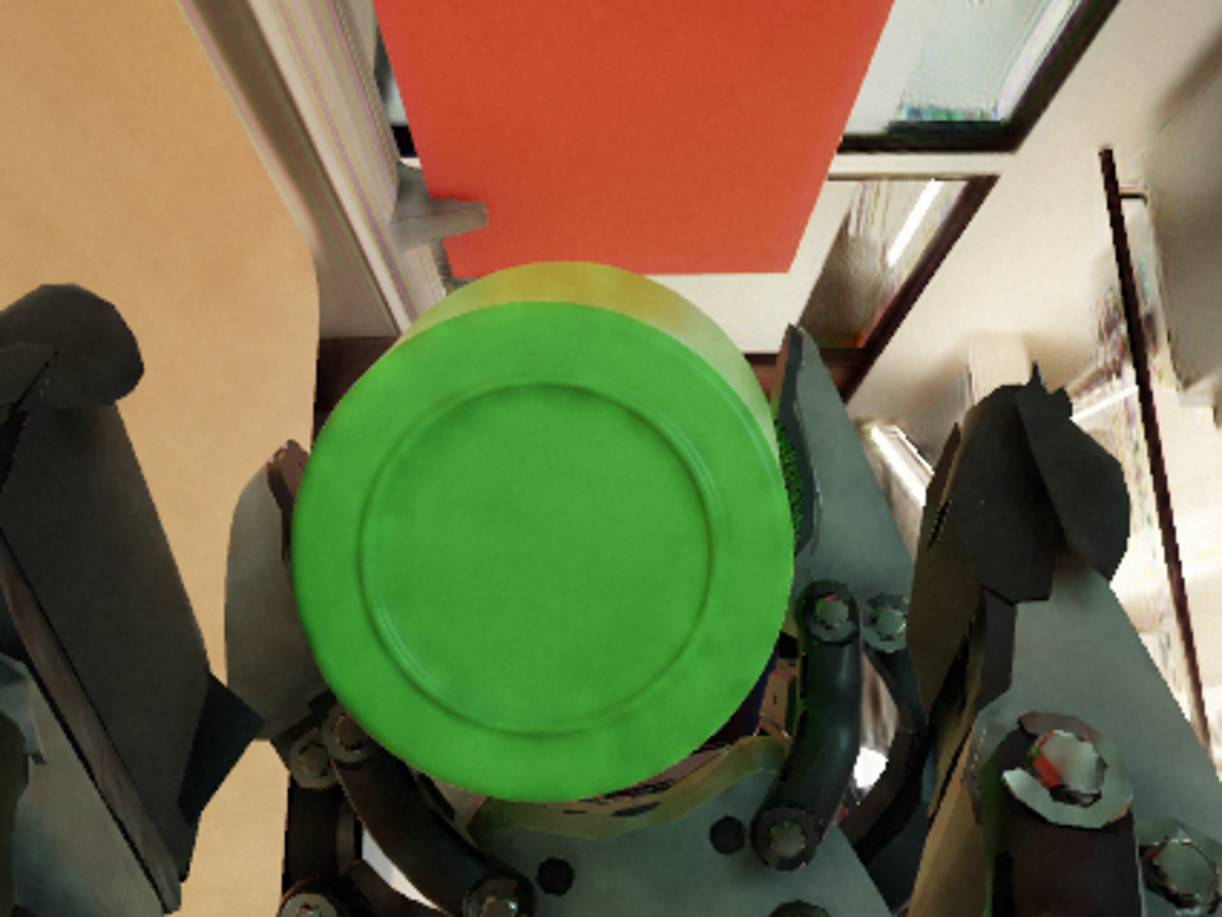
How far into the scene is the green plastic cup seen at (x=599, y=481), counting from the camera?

about 0.121 metres

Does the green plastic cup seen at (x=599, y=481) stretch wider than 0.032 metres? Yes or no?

yes

